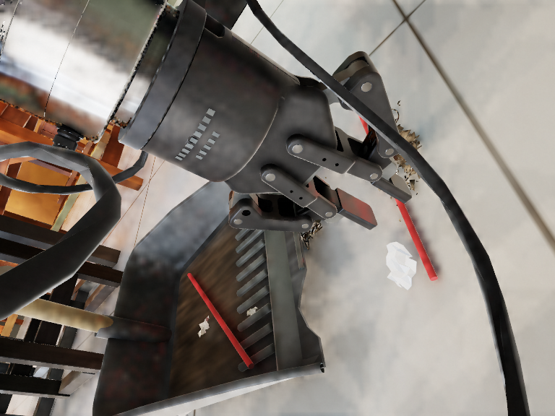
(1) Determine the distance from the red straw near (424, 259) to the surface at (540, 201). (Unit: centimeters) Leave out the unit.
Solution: 7.7
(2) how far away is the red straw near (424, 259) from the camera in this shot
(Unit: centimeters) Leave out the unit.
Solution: 25.6
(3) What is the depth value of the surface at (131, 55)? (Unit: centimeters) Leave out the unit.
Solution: 13.7
